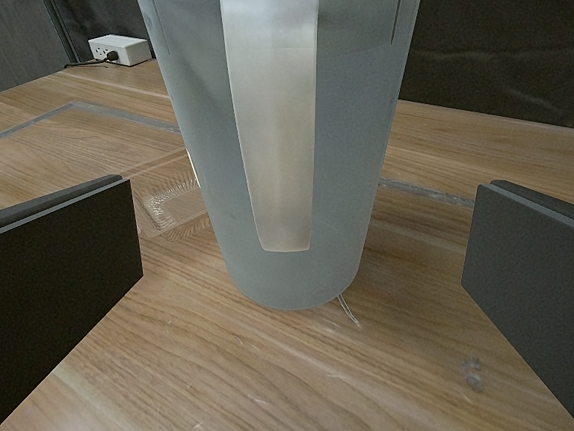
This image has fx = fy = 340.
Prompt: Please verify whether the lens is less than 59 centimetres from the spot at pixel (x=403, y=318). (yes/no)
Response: yes

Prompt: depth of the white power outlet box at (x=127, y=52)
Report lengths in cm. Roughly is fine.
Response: 82

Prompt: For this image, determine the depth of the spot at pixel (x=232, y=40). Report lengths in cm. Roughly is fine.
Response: 11

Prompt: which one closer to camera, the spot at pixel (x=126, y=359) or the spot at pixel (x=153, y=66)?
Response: spot at pixel (x=126, y=359)

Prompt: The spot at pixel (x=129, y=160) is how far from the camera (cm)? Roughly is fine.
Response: 52

